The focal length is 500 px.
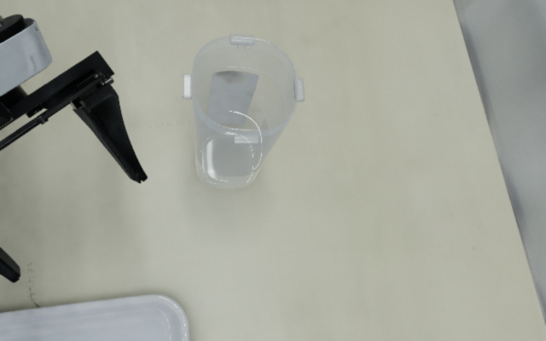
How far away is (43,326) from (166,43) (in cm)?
31.0

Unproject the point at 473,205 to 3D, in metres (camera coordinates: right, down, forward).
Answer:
(0.221, 0.038, 0.548)

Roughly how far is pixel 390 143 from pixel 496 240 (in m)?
0.156

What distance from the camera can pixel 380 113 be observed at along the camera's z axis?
56.5 cm

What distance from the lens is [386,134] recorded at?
0.558m

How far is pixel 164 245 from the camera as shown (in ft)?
1.570

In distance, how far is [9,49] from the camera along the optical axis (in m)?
0.251

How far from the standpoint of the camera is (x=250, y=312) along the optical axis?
18.61 inches

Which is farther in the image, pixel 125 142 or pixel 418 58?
pixel 418 58

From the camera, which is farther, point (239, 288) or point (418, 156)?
point (418, 156)

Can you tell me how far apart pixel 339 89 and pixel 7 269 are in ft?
1.250

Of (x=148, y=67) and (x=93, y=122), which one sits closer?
(x=93, y=122)

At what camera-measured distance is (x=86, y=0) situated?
1.796 feet

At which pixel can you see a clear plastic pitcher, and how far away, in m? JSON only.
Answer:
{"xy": [235, 72], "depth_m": 0.418}

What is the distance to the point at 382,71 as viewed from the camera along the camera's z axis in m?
0.584

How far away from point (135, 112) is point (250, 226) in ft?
0.554

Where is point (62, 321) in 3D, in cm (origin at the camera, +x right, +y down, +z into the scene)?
(-18.6, 13.4, 43.8)

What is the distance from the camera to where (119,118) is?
1.122 feet
